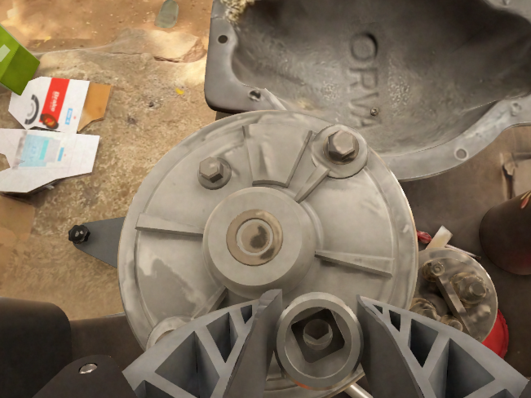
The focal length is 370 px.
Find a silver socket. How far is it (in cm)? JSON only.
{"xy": [342, 349], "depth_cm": 10.9}
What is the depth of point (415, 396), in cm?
6.3
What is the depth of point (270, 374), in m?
0.144
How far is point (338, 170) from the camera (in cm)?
16.4
